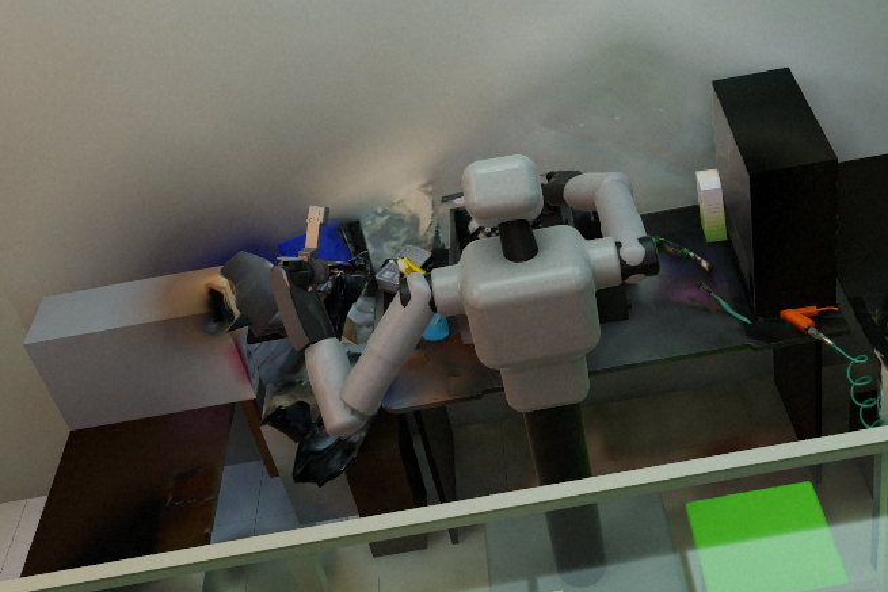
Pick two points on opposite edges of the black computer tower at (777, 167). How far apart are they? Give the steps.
Real size ~ 59.9 cm
Opposite edges: (764, 71), (797, 307)
Size in pixels = sqrt((797 - 764)**2 + (307 - 71)**2) = 238 px
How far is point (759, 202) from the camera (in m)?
2.473
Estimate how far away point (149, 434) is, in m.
3.018
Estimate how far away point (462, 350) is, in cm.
273.5
